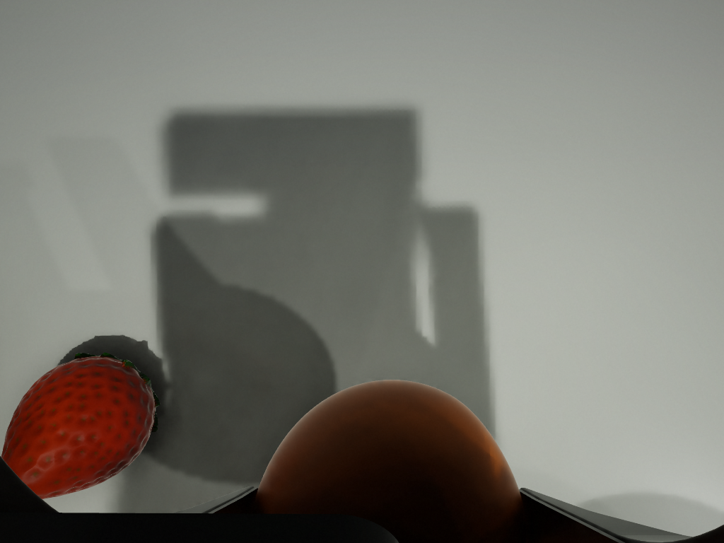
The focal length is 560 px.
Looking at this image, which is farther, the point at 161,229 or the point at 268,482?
the point at 161,229

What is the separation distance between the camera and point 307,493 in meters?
0.128

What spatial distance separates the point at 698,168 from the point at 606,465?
0.133m

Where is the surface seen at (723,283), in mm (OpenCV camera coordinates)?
(154, 5, 238)

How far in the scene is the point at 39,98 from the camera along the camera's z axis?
227 mm

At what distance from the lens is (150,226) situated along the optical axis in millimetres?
225

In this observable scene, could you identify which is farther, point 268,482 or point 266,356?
point 266,356

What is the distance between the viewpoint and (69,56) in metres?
0.229

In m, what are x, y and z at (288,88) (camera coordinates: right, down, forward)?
(-0.031, -0.077, 0.234)

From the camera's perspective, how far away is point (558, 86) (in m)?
0.242

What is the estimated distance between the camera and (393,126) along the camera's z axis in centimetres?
23.5

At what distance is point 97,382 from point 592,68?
0.232m

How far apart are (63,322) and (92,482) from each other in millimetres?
68

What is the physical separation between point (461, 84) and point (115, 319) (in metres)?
0.172

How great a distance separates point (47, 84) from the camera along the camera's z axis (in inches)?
8.97

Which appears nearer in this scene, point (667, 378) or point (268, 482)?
point (268, 482)

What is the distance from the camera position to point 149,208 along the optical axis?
0.226 metres
